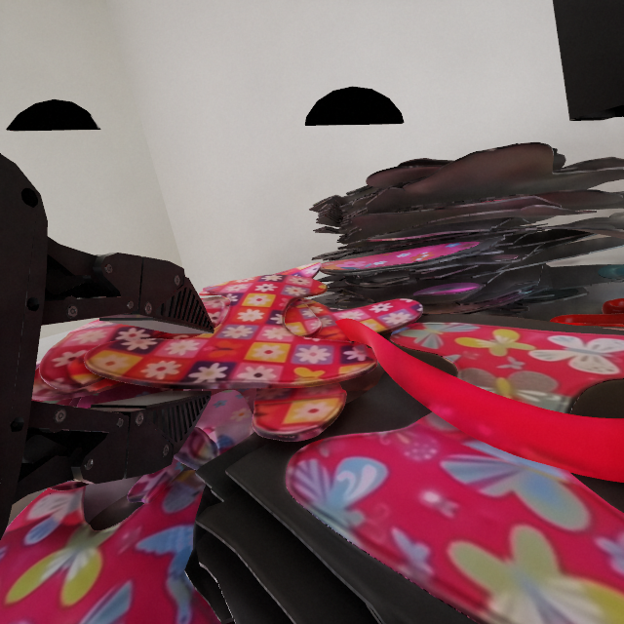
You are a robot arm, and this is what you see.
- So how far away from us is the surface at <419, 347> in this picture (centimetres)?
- 22.2 centimetres
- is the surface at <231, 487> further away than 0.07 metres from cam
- yep
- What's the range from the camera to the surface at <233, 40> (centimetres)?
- 116.5 centimetres
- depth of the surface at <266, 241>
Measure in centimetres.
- 137.9 centimetres
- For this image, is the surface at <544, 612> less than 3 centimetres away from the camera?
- nope
